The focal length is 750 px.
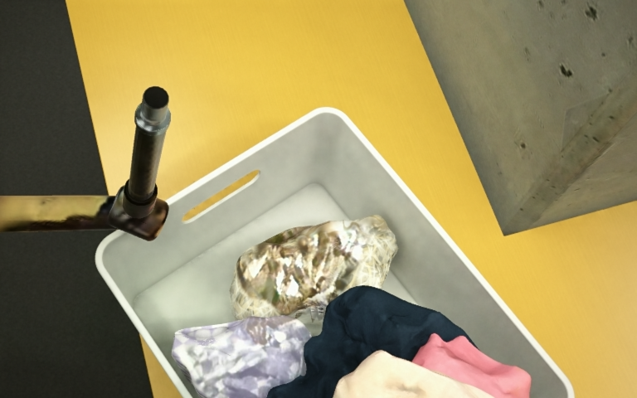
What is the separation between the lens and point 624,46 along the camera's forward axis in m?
0.638

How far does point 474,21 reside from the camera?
0.893 m

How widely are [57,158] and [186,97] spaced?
87.5 centimetres

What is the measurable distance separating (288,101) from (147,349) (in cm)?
35.8

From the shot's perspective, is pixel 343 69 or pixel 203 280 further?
pixel 343 69

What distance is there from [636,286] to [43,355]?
45.71 inches

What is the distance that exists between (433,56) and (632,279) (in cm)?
39.0

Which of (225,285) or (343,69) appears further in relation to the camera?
(343,69)

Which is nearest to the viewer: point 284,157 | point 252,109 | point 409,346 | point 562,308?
point 409,346

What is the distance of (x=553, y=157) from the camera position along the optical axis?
2.609ft

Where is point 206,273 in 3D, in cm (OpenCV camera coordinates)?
(-12.9, 8.6, 86.5)

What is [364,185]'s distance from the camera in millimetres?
820

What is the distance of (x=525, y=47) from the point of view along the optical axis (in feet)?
2.609

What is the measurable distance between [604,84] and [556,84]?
80mm

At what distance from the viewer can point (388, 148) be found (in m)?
0.956

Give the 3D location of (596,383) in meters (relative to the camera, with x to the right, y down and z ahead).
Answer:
(0.319, 0.211, 0.859)

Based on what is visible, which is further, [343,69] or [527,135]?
[343,69]

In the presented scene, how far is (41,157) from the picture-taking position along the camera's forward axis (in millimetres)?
1718

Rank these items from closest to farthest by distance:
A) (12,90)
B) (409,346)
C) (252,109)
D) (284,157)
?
(409,346), (284,157), (252,109), (12,90)

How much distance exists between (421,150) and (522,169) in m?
0.142

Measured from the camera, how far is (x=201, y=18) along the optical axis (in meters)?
1.009

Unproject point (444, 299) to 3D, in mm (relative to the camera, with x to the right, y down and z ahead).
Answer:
(136, 108, 805)

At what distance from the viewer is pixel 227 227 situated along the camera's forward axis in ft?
2.823
